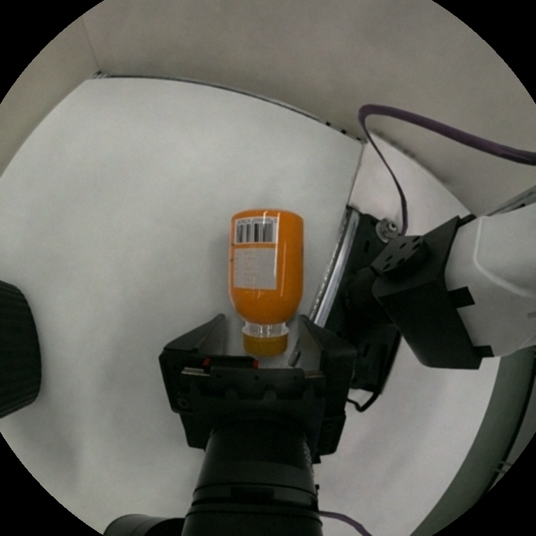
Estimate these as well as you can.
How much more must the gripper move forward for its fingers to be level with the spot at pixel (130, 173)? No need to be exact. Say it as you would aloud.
four centimetres
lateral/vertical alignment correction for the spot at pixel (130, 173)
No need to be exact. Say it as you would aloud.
seventeen centimetres to the left, eighteen centimetres up
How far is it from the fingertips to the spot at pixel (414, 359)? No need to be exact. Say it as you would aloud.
twenty-one centimetres
